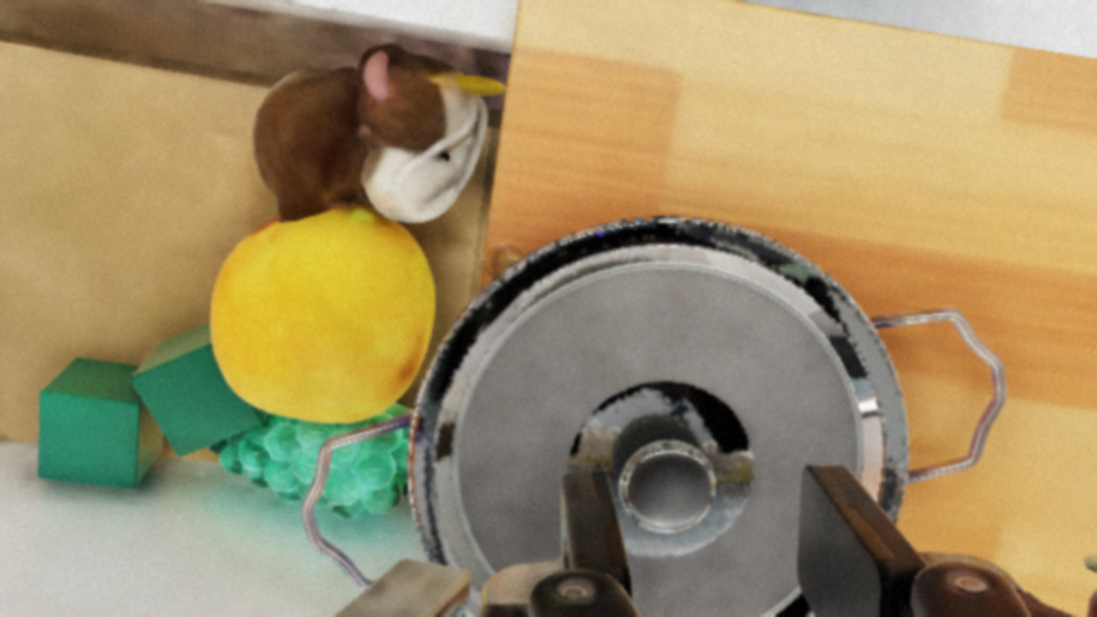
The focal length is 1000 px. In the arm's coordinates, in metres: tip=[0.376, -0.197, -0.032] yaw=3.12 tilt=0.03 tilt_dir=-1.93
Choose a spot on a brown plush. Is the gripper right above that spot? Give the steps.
Brown plush: pixel (364, 141)
Spot straight below the gripper: (681, 469)
Gap right in the picture ≈ -0.068 m
Gap up in the picture ≈ 0.056 m
Picture right, in the arm's axes = (cos(yaw), sin(yaw)) = (cos(3.12), sin(3.12)) = (-1.000, 0.022)
Picture up, in the arm's axes = (-sin(yaw), cos(yaw)) = (-0.022, -1.000)
Move = gap right × picture right + gap up × picture up = -0.068 × (-1.000, 0.022) + 0.056 × (-0.022, -1.000) = (0.067, -0.057) m
New position = tip + move = (0.376, -0.197) + (0.067, -0.057) = (0.443, -0.254) m
Length of the move = √(0.067² + (-0.057)²) = 0.088 m
Lined up (within 0.02 m)? 0.088 ≥ 0.02, so no
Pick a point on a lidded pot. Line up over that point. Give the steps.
Lidded pot: pixel (972, 460)
Spot straight below the gripper: (681, 469)
Gap right in the picture ≈ 0.063 m
Gap up in the picture ≈ -0.007 m
Picture right, in the arm's axes = (cos(yaw), sin(yaw)) = (cos(3.12), sin(3.12)) = (-1.000, 0.022)
Picture up, in the arm's axes = (-sin(yaw), cos(yaw)) = (-0.022, -1.000)
Move = gap right × picture right + gap up × picture up = 0.063 × (-1.000, 0.022) + (-0.007) × (-0.022, -1.000) = (-0.063, 0.008) m
New position = tip + move = (0.376, -0.197) + (-0.063, 0.008) = (0.313, -0.189) m
Length of the move = √((-0.063)² + 0.008²) = 0.064 m
Lined up before moving (within 0.02 m)? 0.064 ≥ 0.02, so no
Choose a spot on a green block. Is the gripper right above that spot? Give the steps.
Green block: pixel (119, 446)
Spot straight below the gripper: (681, 469)
Gap right in the picture ≈ -0.150 m
Gap up in the picture ≈ -0.037 m (as if seen from straight overhead; perspective puts the point's pixel above the landing spot)
Picture right, in the arm's axes = (cos(yaw), sin(yaw)) = (cos(3.12), sin(3.12)) = (-1.000, 0.022)
Picture up, in the arm's axes = (-sin(yaw), cos(yaw)) = (-0.022, -1.000)
Move = gap right × picture right + gap up × picture up = -0.150 × (-1.000, 0.022) + (-0.037) × (-0.022, -1.000) = (0.151, 0.034) m
New position = tip + move = (0.376, -0.197) + (0.151, 0.034) = (0.527, -0.163) m
Length of the move = √(0.151² + 0.034²) = 0.155 m
Lined up (within 0.02 m)? 0.155 ≥ 0.02, so no
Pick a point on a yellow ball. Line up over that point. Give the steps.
Yellow ball: pixel (350, 314)
Spot straight below the gripper: (681, 469)
Gap right in the picture ≈ -0.072 m
Gap up in the picture ≈ 0.012 m
Picture right, in the arm's axes = (cos(yaw), sin(yaw)) = (cos(3.12), sin(3.12)) = (-1.000, 0.022)
Picture up, in the arm's axes = (-sin(yaw), cos(yaw)) = (-0.022, -1.000)
Move = gap right × picture right + gap up × picture up = -0.072 × (-1.000, 0.022) + 0.012 × (-0.022, -1.000) = (0.072, -0.014) m
New position = tip + move = (0.376, -0.197) + (0.072, -0.014) = (0.448, -0.211) m
Length of the move = √(0.072² + (-0.014)²) = 0.073 m
Lined up before moving (within 0.02 m)? 0.073 ≥ 0.02, so no
